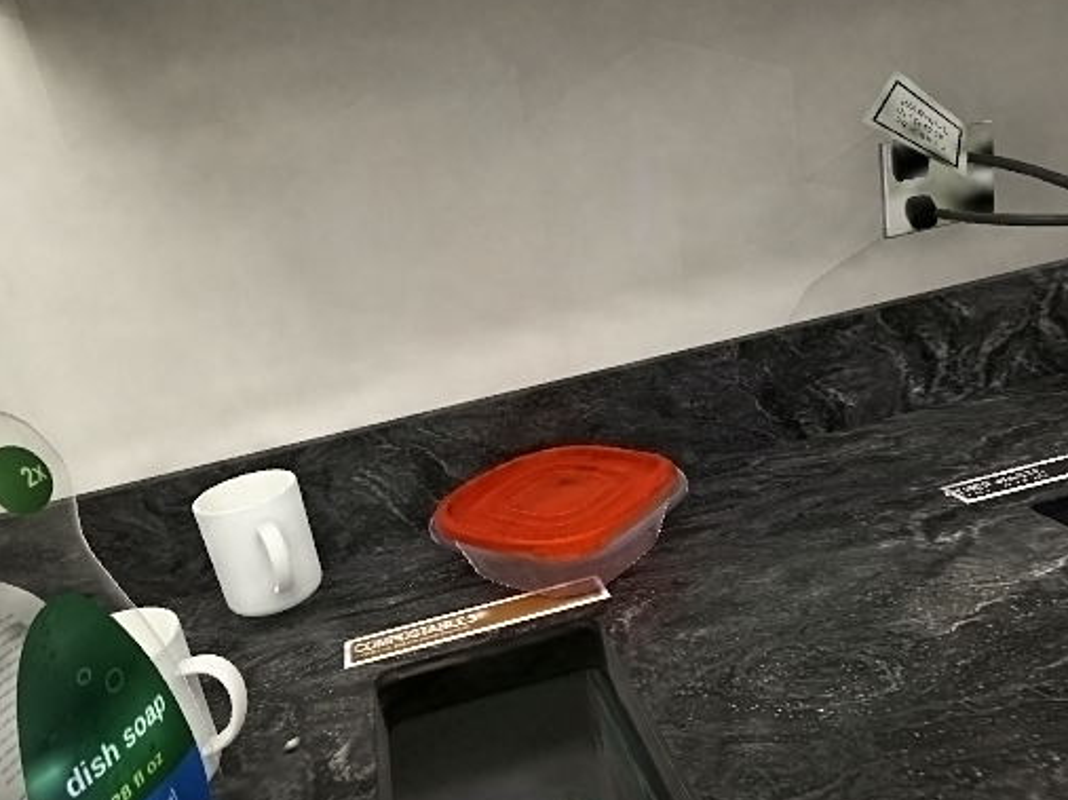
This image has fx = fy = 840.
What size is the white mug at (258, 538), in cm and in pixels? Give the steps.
True span ≈ 11.3 cm
Endpoints: (238, 477), (283, 609)
Apparent span = sqrt((283 - 238)^2 + (609 - 477)^2) = 139 px
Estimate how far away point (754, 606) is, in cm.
51.6
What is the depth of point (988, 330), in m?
0.742
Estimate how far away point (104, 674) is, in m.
0.324
